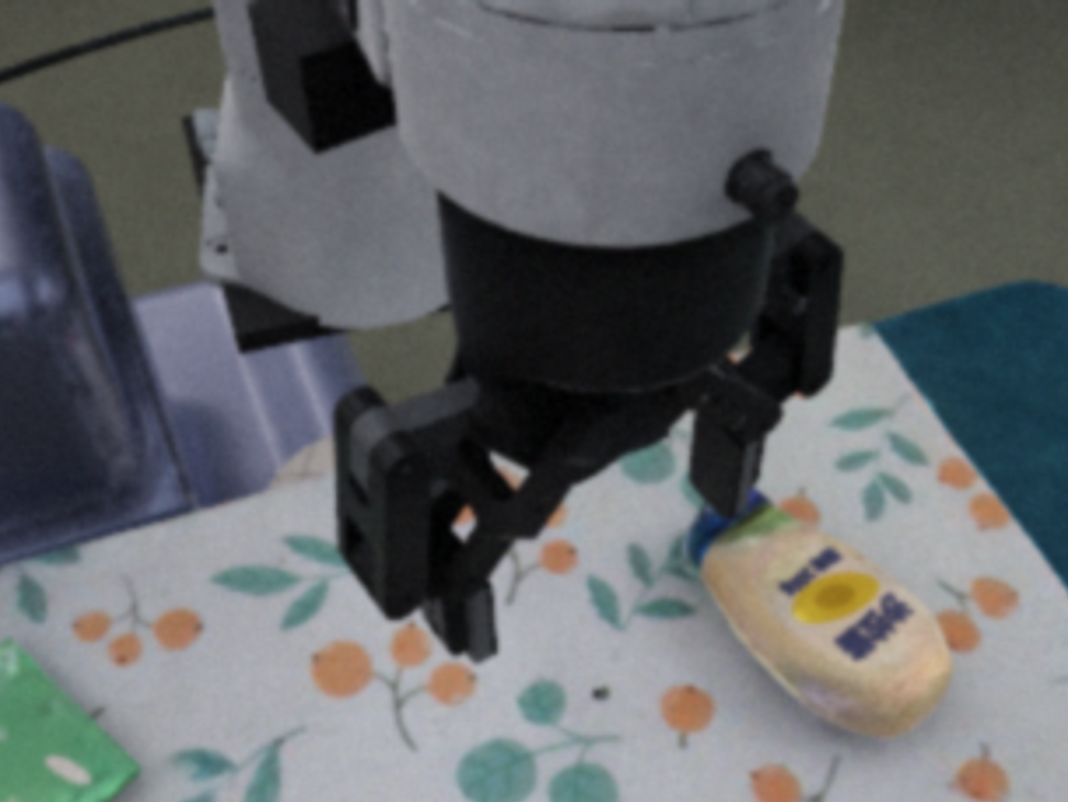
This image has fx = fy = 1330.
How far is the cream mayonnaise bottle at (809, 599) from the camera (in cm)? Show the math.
Real size ≈ 12.2 cm
Edge pixels: (735, 525), (927, 717)
Apparent size = √((927 - 735)² + (717 - 525)²) = 272 px
Distance = focal length · real size / apparent size = 1330 · 12.2 / 272 = 59.7 cm
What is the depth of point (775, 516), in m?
0.624
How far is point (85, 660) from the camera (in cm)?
60.2
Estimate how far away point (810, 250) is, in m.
0.342
